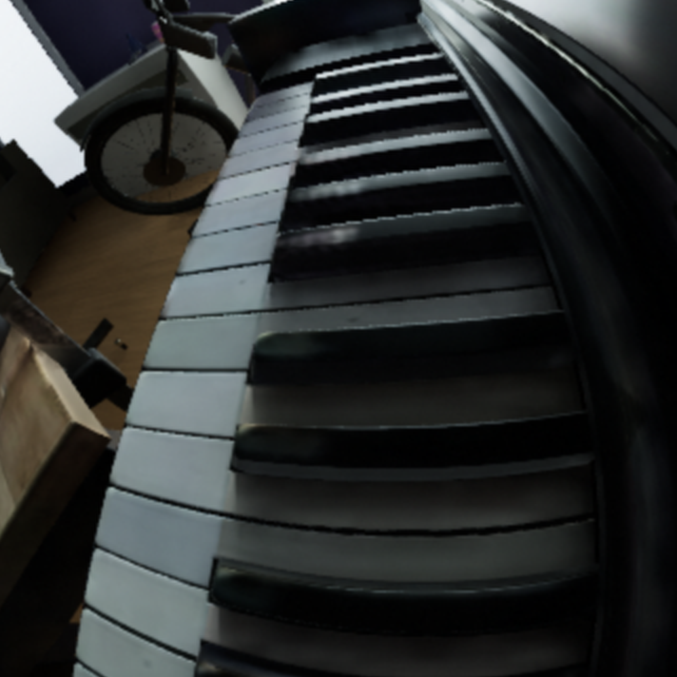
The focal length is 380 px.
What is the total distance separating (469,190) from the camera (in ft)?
0.417

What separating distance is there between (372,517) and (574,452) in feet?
0.169

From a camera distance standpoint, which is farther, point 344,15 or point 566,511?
point 344,15

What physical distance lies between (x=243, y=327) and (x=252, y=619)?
9.5 cm

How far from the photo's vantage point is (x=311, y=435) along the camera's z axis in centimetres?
9.2

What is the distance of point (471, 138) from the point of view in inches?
5.43

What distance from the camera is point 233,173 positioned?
0.617 feet

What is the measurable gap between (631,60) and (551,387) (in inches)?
3.19

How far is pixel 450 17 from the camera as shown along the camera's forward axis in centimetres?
16.6

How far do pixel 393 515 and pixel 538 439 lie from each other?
1.55 inches

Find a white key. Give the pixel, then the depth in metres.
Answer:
(220, 252), 0.155 metres

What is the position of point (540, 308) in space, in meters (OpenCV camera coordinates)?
(0.063, -0.007, 0.105)

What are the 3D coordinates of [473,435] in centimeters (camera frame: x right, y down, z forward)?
(3.2, 2.3, 8.2)

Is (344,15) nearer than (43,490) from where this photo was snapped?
No

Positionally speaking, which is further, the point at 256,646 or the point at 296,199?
the point at 296,199

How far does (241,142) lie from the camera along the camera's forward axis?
0.207 meters

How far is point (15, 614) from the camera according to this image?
0.436ft

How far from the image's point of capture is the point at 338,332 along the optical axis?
105 mm
